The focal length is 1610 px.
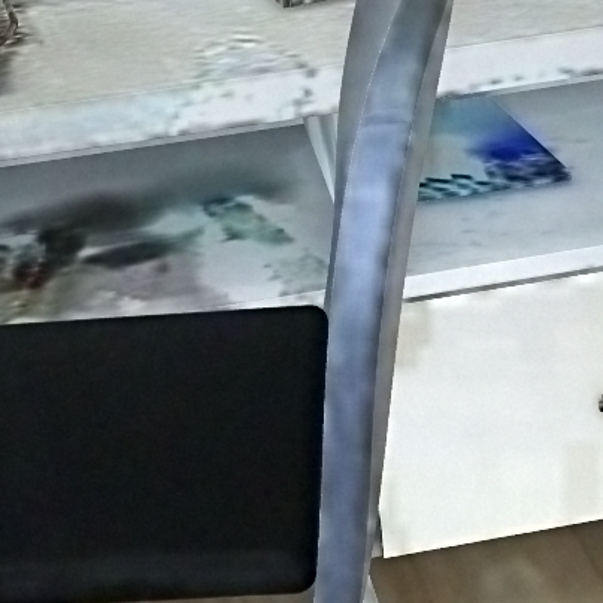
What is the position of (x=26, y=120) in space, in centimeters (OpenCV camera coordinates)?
(-22.2, -14.6, 130.1)

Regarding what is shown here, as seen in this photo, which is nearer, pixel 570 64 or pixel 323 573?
pixel 323 573

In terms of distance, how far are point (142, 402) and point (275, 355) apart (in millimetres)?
105

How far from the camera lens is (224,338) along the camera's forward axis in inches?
47.23

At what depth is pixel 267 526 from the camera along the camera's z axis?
986mm

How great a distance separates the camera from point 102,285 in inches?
57.63

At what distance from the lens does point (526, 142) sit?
1.64 m

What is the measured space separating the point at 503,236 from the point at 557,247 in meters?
0.05

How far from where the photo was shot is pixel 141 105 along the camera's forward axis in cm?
130.9

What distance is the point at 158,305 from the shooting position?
1.42 m

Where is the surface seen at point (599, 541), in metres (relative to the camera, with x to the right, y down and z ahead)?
(0.319, 0.257, 1.719)

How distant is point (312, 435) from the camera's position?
1.08 m

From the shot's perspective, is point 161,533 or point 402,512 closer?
point 161,533

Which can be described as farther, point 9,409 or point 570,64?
point 570,64

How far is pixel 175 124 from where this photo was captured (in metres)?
1.32

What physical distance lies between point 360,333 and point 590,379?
721mm

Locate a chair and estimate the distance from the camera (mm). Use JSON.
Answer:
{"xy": [251, 433], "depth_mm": 1080}

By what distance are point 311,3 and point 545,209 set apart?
0.962 ft
